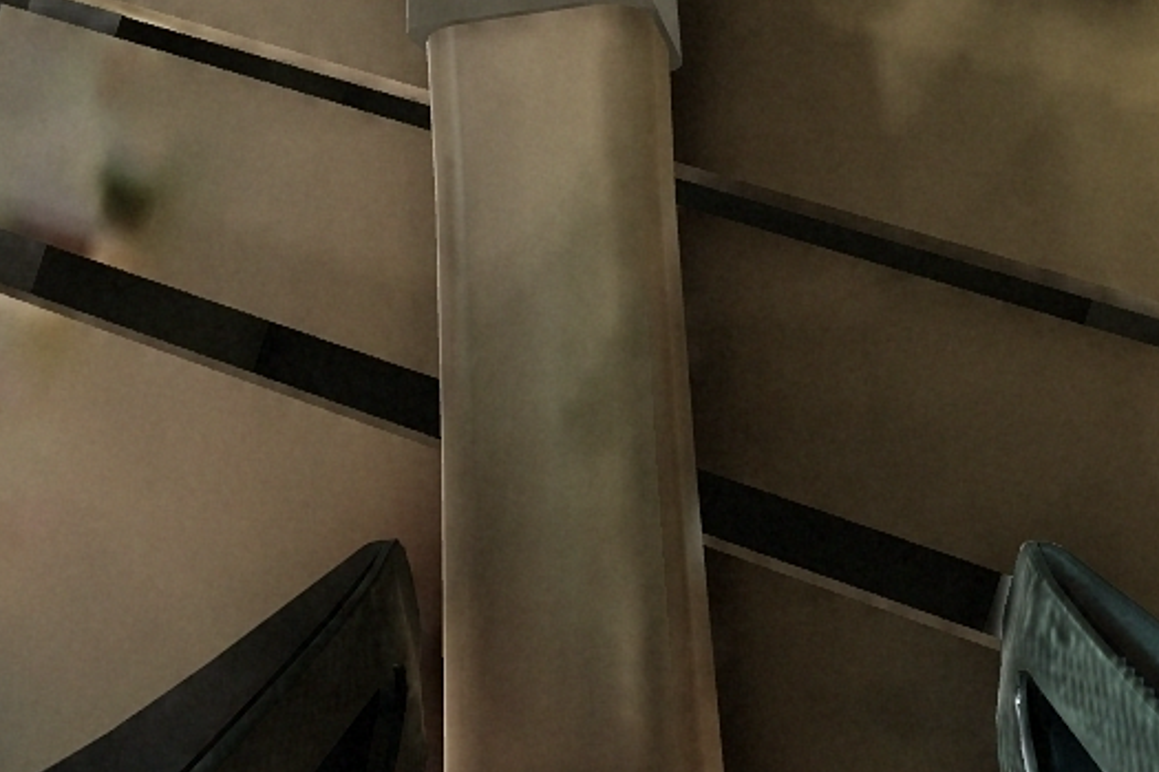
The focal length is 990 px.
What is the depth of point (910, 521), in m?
0.141
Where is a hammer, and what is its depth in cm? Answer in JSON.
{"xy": [555, 594], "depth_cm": 11.1}
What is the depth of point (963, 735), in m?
0.130
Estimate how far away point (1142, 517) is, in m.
0.136
